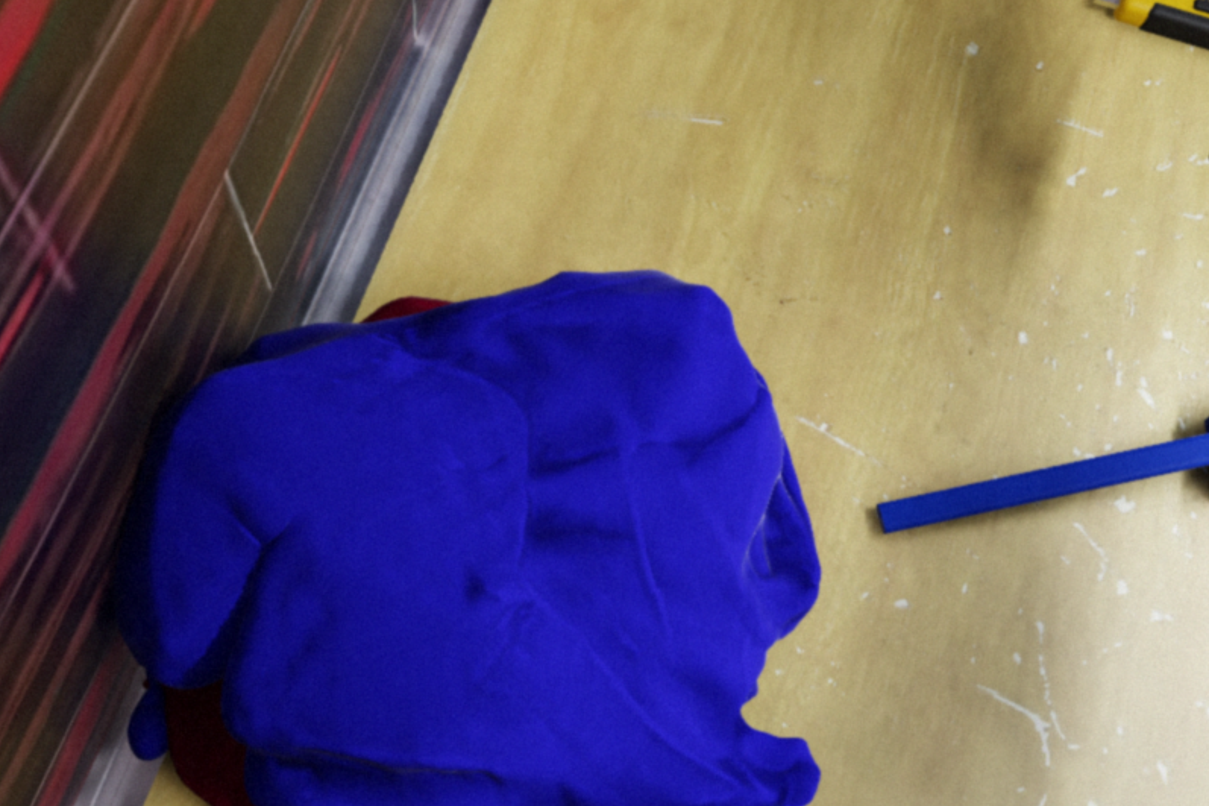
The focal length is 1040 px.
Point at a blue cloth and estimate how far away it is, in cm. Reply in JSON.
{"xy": [325, 547], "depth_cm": 45.2}
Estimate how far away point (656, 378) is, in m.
0.473
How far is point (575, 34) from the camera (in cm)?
67.9
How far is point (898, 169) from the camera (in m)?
0.666
